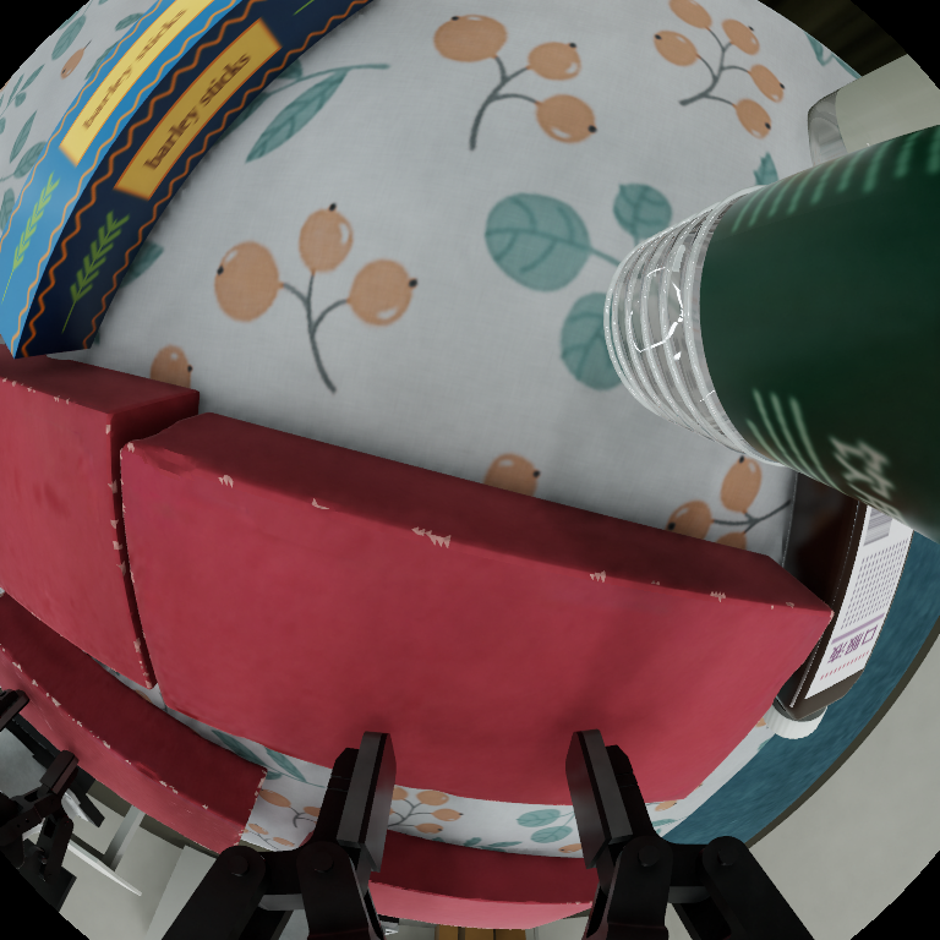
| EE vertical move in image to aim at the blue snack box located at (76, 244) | up |
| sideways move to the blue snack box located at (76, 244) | 14 centimeters left |
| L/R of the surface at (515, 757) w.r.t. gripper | right |
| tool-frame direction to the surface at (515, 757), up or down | down |
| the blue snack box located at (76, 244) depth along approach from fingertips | 3 centimeters |
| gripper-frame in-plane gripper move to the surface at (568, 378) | 3 centimeters right and 10 centimeters up |
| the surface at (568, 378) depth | 13 centimeters |
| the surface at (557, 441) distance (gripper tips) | 10 centimeters |
